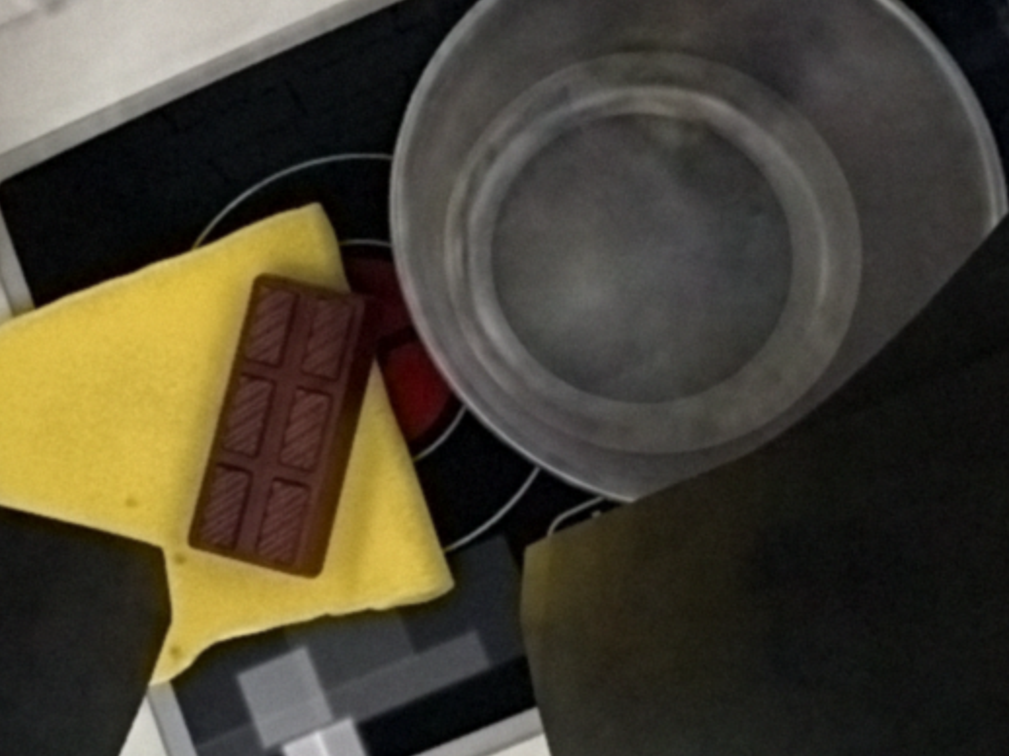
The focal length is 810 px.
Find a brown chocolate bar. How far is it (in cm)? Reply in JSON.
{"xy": [302, 447], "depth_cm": 18.8}
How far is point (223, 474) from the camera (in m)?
0.188
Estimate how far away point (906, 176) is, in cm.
17.6
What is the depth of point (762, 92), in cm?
19.9
